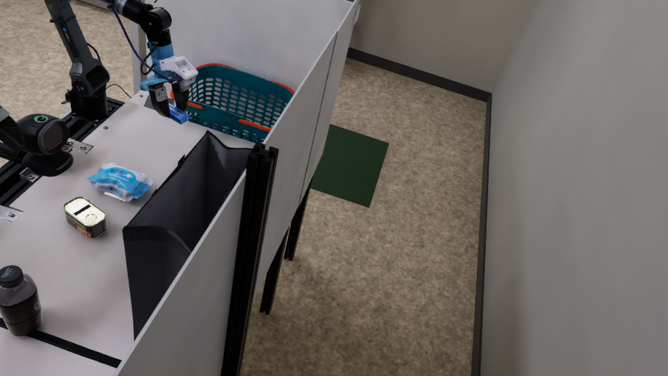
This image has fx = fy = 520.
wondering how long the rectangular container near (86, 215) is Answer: 0.11 m end to end.
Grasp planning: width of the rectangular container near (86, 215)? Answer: Somewhere near 0.07 m.
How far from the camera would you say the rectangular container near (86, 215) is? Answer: About 1.23 m from the camera.
